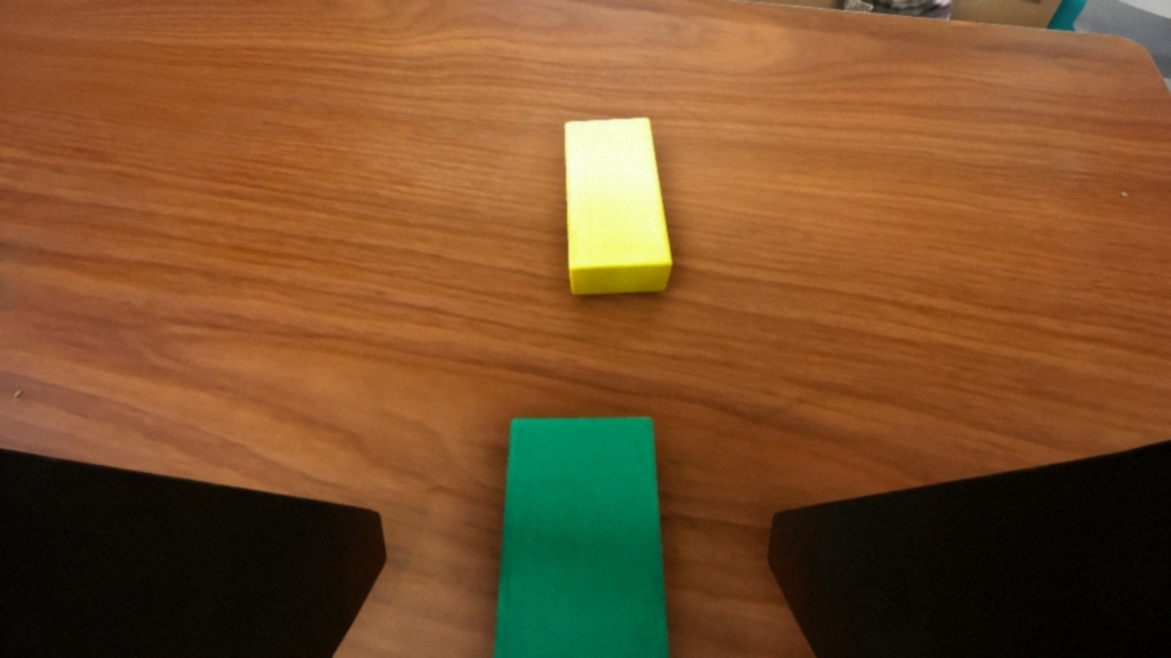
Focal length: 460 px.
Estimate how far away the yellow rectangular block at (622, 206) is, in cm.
13.7
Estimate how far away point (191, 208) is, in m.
0.160
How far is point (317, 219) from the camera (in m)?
0.157
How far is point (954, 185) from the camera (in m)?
0.156
